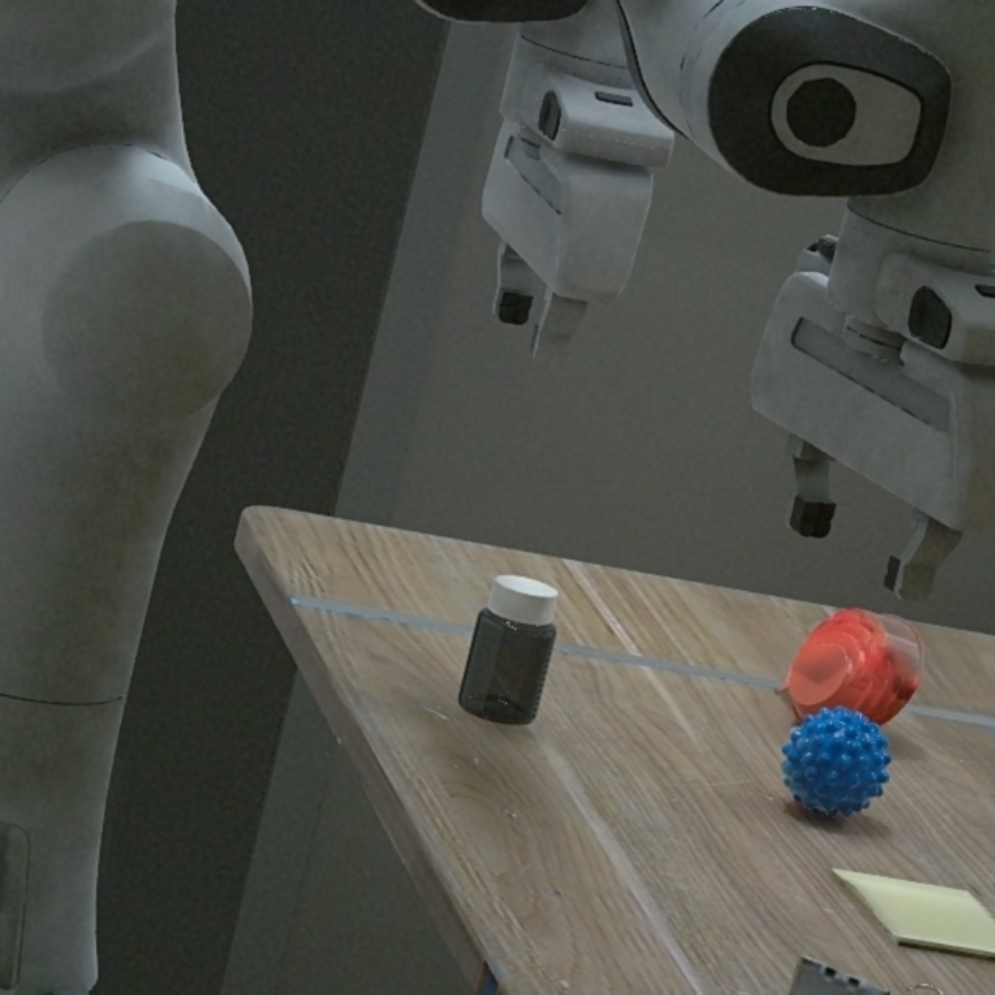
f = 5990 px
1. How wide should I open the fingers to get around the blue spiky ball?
~0.2 ft
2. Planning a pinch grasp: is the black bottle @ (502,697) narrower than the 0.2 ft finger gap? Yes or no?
yes
